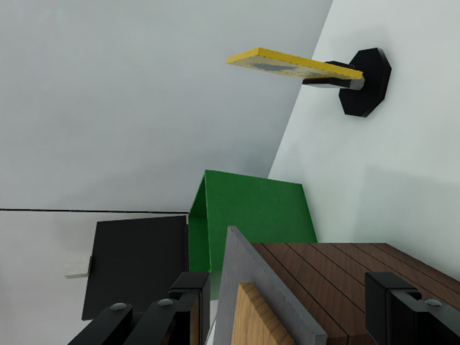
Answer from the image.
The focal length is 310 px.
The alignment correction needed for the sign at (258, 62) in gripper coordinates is 0.007m to the left and 0.124m up.
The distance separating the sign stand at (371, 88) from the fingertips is 0.207m.
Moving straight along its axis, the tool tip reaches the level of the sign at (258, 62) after 0.119m.
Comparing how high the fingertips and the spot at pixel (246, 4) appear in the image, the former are lower.
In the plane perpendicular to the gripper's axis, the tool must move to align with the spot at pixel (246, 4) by 0.018m to the left and 0.216m up.
